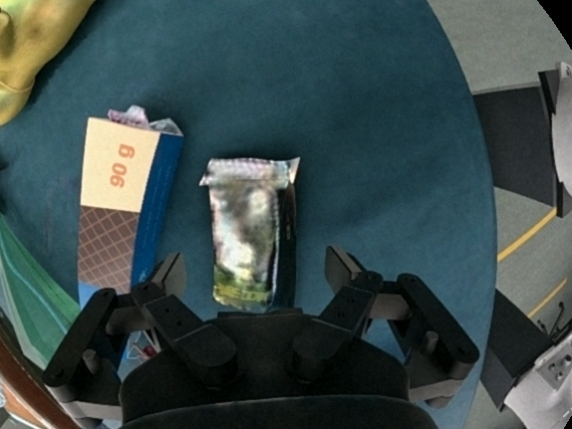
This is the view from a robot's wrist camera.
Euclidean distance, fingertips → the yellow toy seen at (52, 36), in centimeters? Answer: 22.6 cm
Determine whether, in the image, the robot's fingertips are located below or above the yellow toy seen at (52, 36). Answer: below
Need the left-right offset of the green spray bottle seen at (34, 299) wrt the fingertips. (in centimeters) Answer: left: 22.1 cm
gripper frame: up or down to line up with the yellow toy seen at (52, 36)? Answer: up
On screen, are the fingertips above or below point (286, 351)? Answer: above
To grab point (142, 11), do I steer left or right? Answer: left
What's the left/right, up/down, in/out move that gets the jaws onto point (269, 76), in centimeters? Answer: right: 1.1 cm, up: 11.8 cm, forward: 3.3 cm
